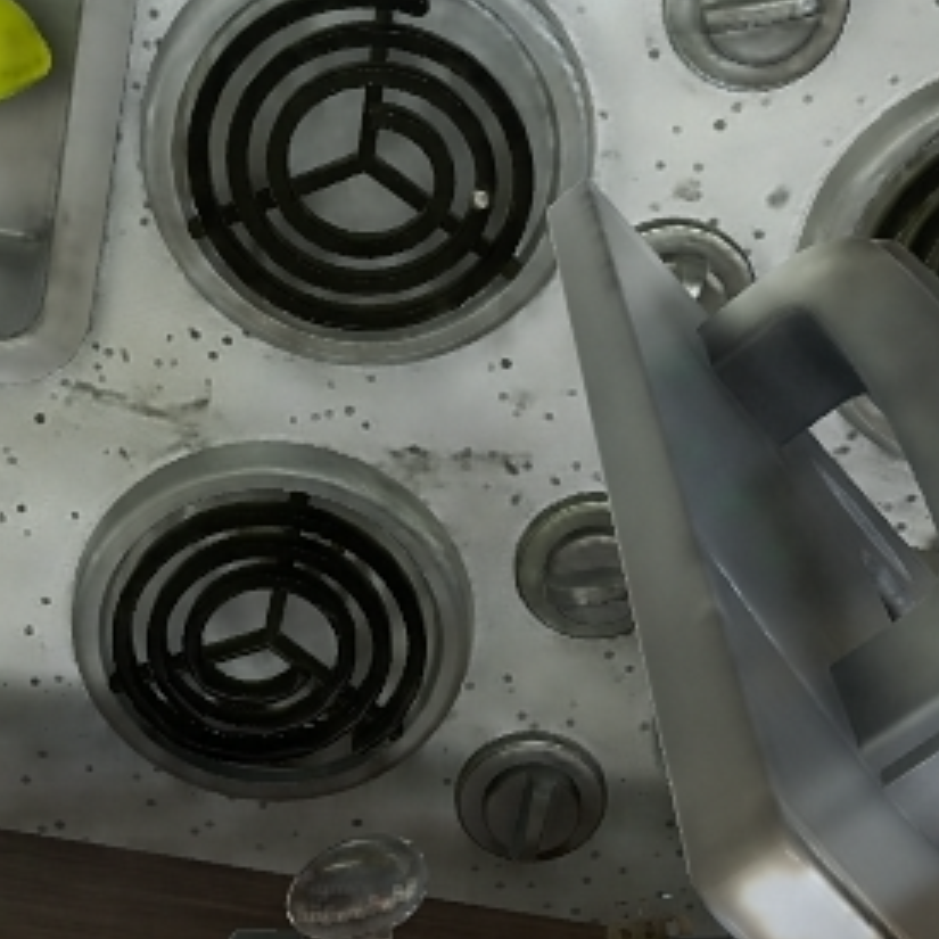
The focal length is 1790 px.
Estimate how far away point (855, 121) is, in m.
0.534
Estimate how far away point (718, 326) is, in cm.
26.9
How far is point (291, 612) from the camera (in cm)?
59.8
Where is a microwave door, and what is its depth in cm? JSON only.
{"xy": [927, 715], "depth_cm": 17.3}
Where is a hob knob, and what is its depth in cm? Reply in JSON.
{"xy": [520, 817], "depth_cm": 62.4}
